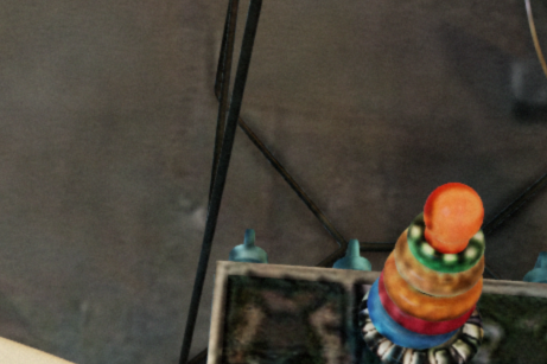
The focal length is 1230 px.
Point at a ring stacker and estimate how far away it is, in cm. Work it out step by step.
Pixel: (433, 295)
Edges: (377, 278), (482, 280)
Apparent size = √((482 - 377)² + (280 - 278)²) = 105 px
Physical size ≈ 9.3 cm
Depth = focal length · physical size / apparent size = 1230 · 9.3 / 105 = 108.9 cm
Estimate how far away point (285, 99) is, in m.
1.843
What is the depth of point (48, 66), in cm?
185.8
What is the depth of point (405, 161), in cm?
178.0
